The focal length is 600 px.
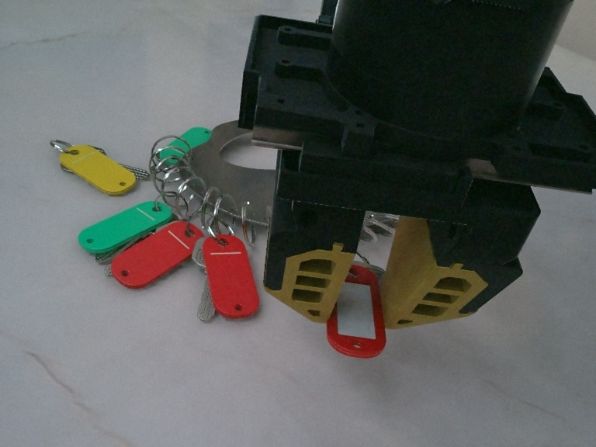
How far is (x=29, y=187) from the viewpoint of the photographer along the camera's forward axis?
13.10 inches

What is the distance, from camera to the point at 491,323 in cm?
29.9

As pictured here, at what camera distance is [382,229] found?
0.350 meters

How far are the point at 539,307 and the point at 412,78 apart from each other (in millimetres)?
212

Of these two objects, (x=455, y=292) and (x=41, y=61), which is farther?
(x=41, y=61)

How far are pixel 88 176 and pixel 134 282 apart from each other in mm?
92

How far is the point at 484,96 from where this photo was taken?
144 millimetres

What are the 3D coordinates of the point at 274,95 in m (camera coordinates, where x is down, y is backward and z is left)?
(-0.033, -0.154, 0.006)

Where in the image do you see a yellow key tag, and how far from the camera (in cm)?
[91,159], 35.2 cm

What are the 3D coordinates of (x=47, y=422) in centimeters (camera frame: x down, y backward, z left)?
(7.3, -22.1, 9.2)

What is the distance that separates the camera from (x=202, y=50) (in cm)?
52.5

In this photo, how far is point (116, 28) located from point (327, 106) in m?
0.436

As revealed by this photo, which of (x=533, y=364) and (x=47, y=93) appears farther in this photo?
(x=47, y=93)

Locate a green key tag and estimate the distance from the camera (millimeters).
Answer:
[133, 220], 312 millimeters

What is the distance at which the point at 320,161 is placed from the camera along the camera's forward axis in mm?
151

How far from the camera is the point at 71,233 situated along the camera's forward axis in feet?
1.007

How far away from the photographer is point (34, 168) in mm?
348

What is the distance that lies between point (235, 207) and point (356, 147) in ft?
0.605

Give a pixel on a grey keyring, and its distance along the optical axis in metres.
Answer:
(255, 199), 0.337 metres

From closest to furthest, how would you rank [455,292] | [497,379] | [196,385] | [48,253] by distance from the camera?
[455,292] < [196,385] < [497,379] < [48,253]

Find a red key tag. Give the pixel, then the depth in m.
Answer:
(240, 289), 0.283 m
